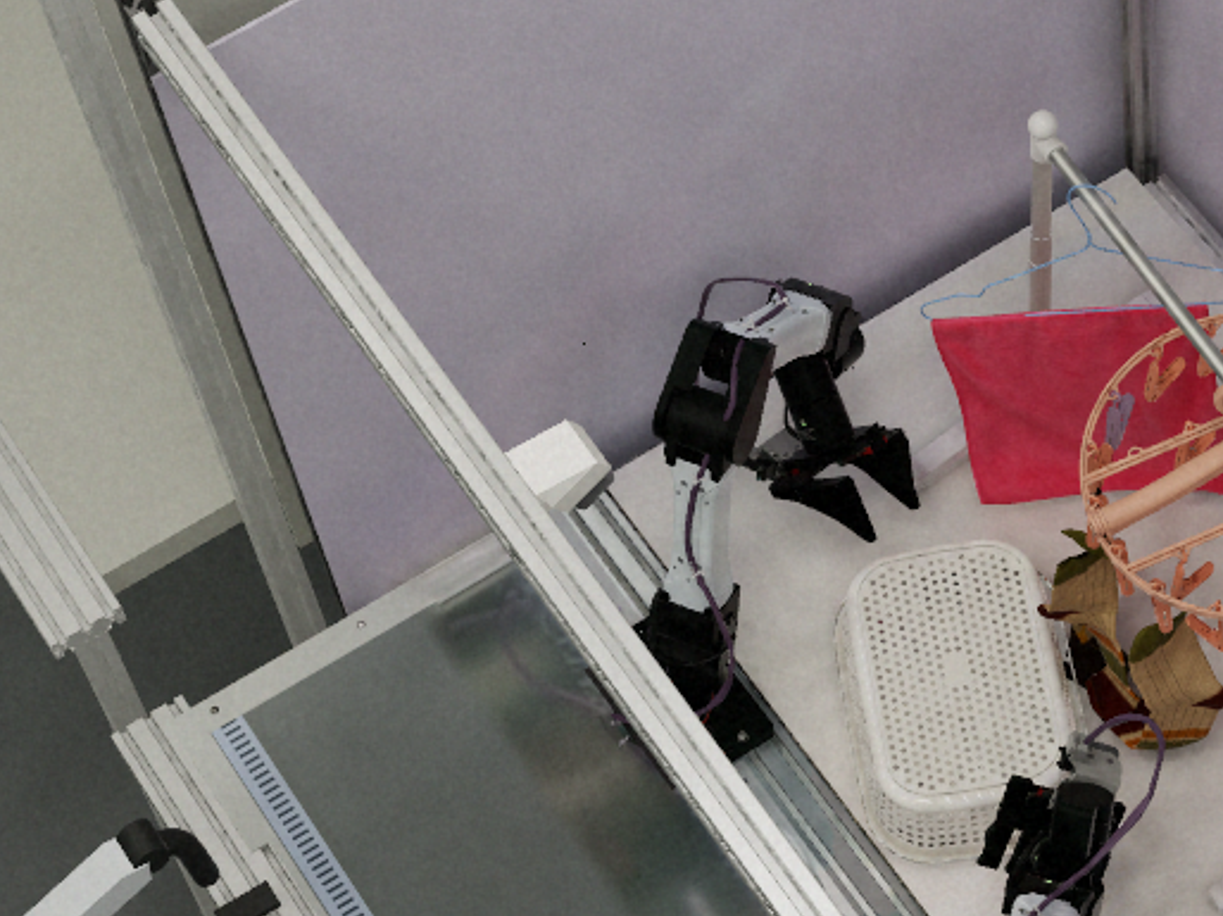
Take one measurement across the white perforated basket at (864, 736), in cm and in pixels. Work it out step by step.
True span ≈ 24.5 cm
Edge pixels: (847, 724), (1075, 678)
Apparent span = sqrt((1075 - 847)^2 + (724 - 678)^2) = 233 px
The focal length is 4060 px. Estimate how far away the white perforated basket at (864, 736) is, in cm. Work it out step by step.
Distance from the camera = focal length * true span / apparent span = 4060 * 24.5 / 233 = 426.9 cm
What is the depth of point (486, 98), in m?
3.953
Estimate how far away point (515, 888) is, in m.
4.253
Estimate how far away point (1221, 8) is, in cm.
425.9
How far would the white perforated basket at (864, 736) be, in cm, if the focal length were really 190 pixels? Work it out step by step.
Distance from the camera = focal length * true span / apparent span = 190 * 24.5 / 233 = 20.0 cm
